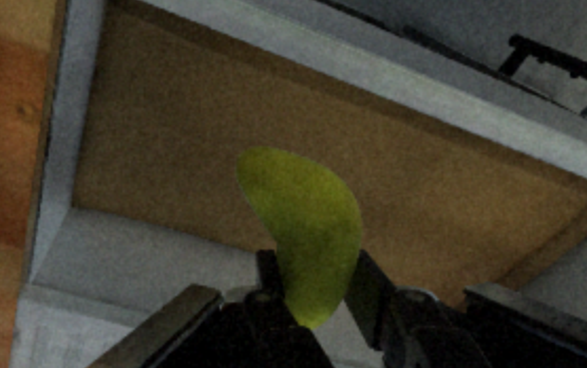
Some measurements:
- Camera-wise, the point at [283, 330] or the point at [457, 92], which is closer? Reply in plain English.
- The point at [283, 330].
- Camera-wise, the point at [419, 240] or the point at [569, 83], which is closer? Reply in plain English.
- The point at [419, 240].
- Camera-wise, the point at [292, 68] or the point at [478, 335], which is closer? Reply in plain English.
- The point at [478, 335].
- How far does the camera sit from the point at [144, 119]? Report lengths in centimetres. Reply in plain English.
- Estimated at 23.7cm.
